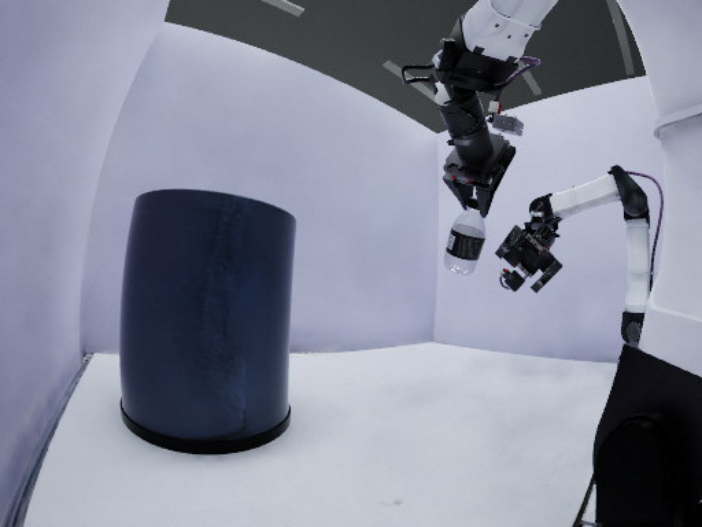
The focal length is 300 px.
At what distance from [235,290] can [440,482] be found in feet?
0.881

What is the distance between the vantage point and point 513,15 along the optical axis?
177 mm

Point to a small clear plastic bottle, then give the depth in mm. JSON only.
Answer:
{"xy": [470, 239], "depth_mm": 454}

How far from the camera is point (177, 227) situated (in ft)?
0.830

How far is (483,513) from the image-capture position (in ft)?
0.549

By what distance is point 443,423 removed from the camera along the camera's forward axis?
14.41 inches

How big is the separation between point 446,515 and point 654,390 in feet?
0.632

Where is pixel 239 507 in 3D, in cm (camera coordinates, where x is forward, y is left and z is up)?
(17.0, 8.6, -18.8)

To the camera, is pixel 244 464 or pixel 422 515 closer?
pixel 422 515

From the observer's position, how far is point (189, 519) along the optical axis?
0.458ft

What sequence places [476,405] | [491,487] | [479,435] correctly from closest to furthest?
1. [491,487]
2. [479,435]
3. [476,405]

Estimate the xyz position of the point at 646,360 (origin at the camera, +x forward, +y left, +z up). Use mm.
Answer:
(69, -108, -35)

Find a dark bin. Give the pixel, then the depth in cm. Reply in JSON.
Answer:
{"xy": [191, 375], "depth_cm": 24.3}

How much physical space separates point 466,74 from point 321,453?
1.474 ft

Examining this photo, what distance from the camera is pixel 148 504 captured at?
139 mm

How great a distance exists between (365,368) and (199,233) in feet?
1.749

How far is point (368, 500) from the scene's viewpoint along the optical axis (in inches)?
7.83

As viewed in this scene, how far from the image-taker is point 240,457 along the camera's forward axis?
0.246m

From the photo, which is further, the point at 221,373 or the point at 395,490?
the point at 221,373
